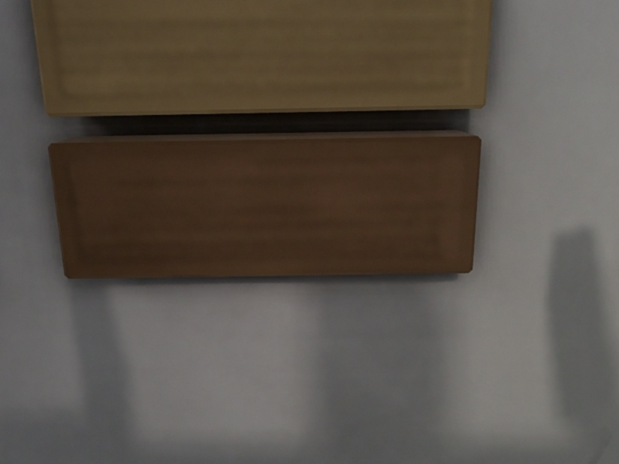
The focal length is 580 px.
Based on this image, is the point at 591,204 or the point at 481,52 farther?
the point at 591,204

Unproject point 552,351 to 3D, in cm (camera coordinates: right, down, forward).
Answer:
(4.7, 2.3, 11.3)

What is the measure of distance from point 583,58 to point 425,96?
0.033m

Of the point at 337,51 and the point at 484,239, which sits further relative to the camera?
the point at 484,239

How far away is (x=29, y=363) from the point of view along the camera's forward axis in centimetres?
11.1

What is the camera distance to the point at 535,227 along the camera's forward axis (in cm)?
10.6

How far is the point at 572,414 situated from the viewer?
0.116 metres

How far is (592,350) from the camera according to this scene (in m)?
0.113

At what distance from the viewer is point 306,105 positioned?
8.7 cm

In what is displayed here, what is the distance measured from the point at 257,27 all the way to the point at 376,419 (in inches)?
3.04

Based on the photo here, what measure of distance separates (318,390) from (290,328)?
1.4 centimetres

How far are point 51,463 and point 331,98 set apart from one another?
3.66 inches

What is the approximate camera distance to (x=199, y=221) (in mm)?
91

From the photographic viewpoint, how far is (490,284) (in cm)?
10.9

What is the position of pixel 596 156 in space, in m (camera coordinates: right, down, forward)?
(0.051, -0.013, 0.103)

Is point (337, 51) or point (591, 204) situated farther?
point (591, 204)

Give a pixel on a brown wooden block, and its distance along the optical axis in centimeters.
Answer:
[305,222], 9.1 centimeters

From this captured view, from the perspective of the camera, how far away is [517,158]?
103 mm
